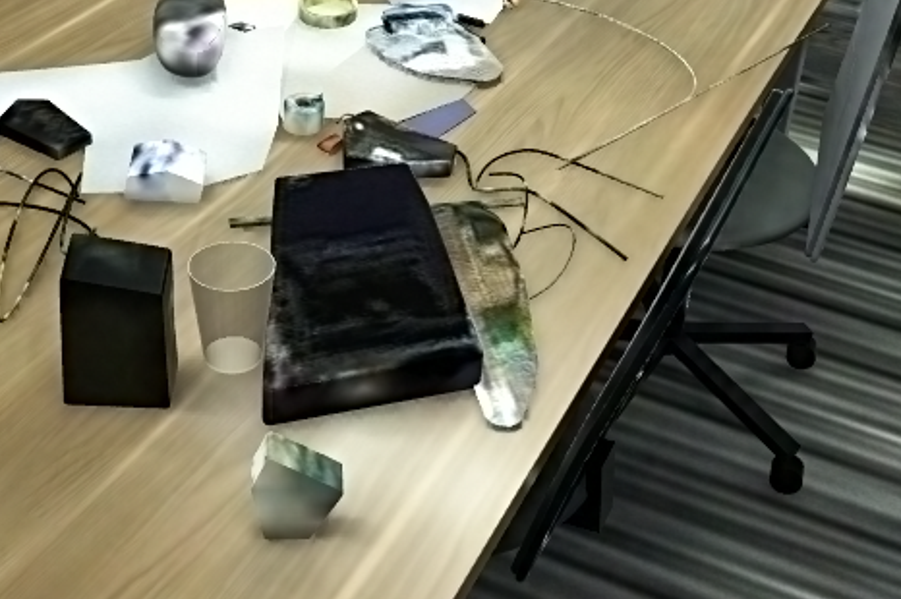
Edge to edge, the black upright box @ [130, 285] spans 0.1 meters.
